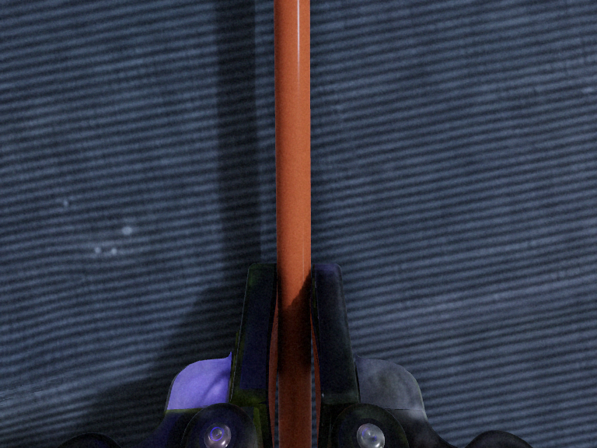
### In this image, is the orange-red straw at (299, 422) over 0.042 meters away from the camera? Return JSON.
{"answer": true}

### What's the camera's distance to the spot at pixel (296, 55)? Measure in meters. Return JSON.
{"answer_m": 0.088}

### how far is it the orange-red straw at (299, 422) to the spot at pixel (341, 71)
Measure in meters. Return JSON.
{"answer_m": 0.094}

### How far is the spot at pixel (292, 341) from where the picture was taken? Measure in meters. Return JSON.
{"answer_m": 0.094}

